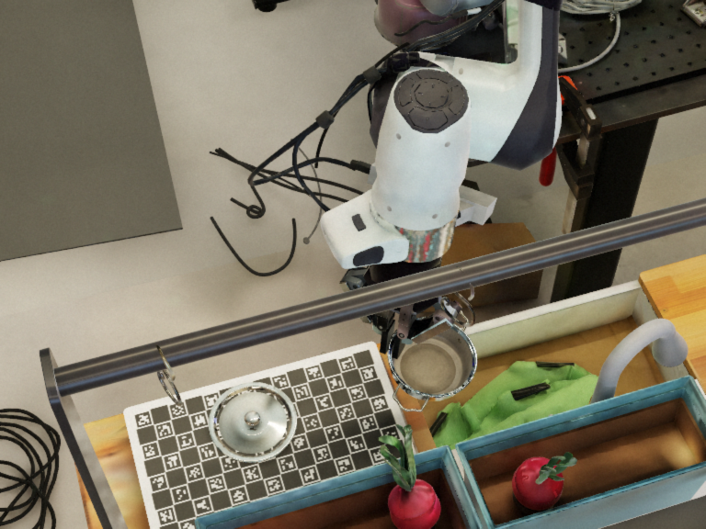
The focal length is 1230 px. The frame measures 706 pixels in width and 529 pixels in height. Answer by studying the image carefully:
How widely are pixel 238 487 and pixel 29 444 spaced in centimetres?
81.9

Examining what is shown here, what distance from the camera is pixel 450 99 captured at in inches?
43.45

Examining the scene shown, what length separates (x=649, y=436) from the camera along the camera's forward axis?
4.259ft

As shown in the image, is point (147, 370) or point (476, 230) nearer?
point (147, 370)

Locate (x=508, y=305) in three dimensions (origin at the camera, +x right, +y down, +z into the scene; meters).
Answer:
(0.280, 0.073, 2.208)

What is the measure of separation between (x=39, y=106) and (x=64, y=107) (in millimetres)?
51

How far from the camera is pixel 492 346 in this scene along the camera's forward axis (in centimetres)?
155.6

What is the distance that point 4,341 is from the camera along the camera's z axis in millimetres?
2173

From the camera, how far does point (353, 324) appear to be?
2.187 metres

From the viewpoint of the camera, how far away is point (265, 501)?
3.938 ft

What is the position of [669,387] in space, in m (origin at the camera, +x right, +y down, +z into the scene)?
(0.327, 0.127, 1.272)

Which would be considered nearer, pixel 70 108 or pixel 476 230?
pixel 476 230

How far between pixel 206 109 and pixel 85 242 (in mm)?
394

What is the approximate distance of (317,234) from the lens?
2304 millimetres

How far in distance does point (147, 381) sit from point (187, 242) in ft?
0.989

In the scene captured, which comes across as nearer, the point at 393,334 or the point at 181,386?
the point at 393,334

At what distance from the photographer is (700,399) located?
4.125 ft

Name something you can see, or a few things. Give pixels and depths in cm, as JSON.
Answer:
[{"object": "red toy vegetable", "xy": [540, 490], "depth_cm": 120.5}, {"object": "steel lid", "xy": [252, 414], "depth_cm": 137.3}, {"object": "grey faucet", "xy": [672, 343], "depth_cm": 128.8}]
